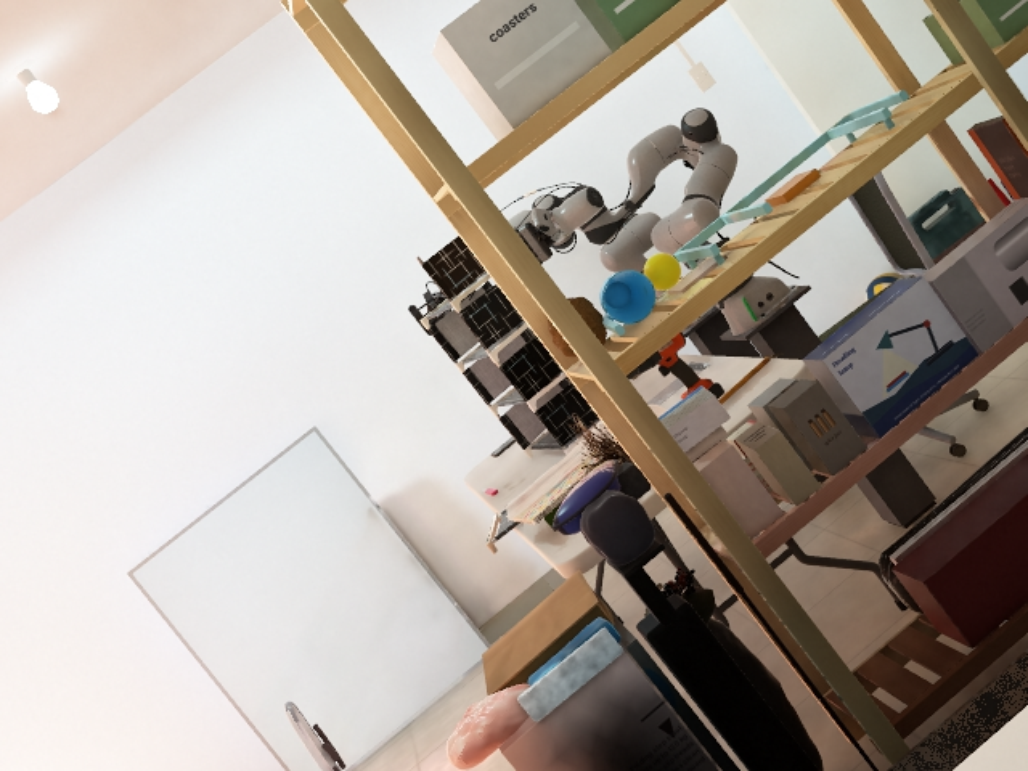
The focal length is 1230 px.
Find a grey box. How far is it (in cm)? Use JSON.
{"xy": [821, 442], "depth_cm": 247.6}
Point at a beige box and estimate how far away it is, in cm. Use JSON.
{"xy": [771, 444], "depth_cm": 245.8}
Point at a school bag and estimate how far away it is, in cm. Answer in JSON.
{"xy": [603, 489], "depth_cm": 250.7}
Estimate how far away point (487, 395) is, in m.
4.027
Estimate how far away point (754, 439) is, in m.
2.520
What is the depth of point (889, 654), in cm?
281.2
